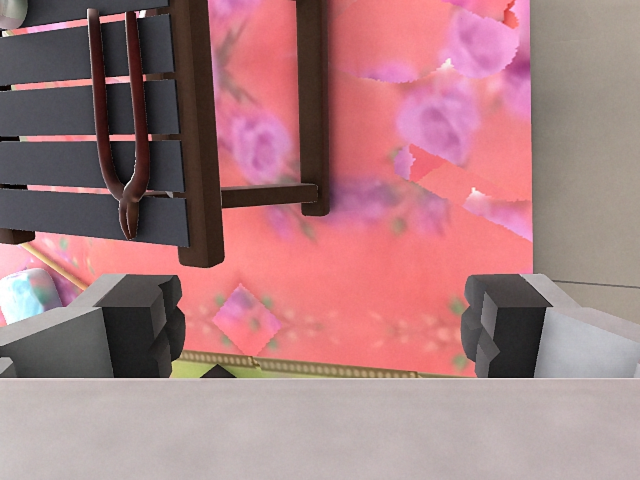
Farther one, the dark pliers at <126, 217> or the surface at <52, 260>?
the surface at <52, 260>

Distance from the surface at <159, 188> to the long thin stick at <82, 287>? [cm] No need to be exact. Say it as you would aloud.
fifty centimetres

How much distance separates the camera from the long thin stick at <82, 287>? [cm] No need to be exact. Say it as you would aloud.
seventy-four centimetres

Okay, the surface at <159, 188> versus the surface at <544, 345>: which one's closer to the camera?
the surface at <544, 345>

